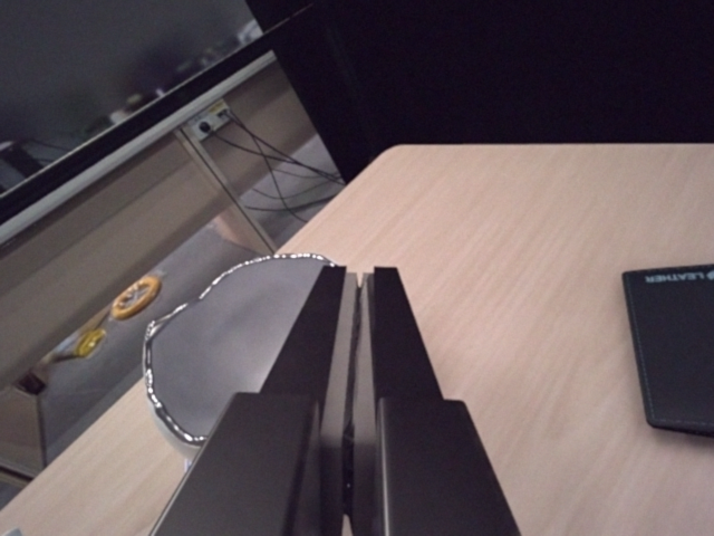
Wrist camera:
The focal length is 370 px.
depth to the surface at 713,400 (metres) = 0.162
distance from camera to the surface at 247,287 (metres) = 0.270
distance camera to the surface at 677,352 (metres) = 0.182
